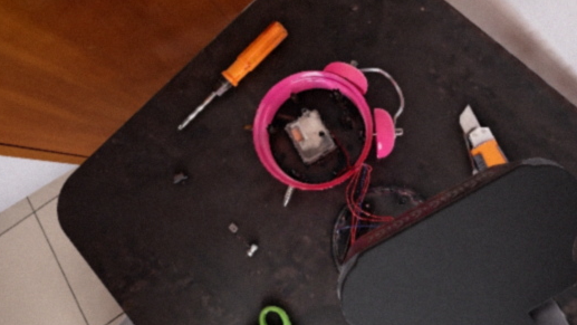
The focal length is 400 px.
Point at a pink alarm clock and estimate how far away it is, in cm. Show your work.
Location: (285, 139)
Edge pixels: (302, 72), (355, 171)
Apparent span = sqrt((355 - 302)**2 + (171 - 72)**2) = 112 px
True span ~ 11.2 cm
Depth = focal length * true span / apparent span = 400 * 11.2 / 112 = 40.0 cm
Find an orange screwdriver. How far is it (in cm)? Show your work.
Location: (248, 59)
Edge pixels: (177, 130), (282, 25)
Apparent span = sqrt((282 - 177)**2 + (130 - 25)**2) = 148 px
True span ~ 16.5 cm
Depth = focal length * true span / apparent span = 400 * 16.5 / 148 = 44.6 cm
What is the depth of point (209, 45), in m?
0.48
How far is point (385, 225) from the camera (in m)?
0.18
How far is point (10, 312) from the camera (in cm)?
114.5
